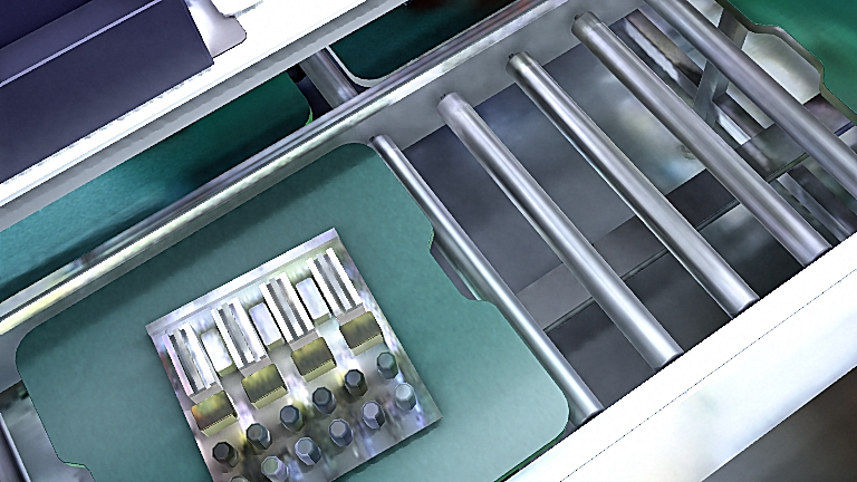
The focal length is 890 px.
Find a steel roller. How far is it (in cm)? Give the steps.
Pixel: (642, 198)
Endpoints: (617, 193), (640, 171)
Apparent size = sqrt((640 - 617)^2 + (193 - 171)^2) = 32 px
Actual size ≈ 3.9 cm
Distance = focal length * actual size / apparent size = 890 * 3.9 / 32 = 108.5 cm
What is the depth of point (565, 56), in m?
2.097
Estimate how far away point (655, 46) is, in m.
1.816
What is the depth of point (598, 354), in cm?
176.2
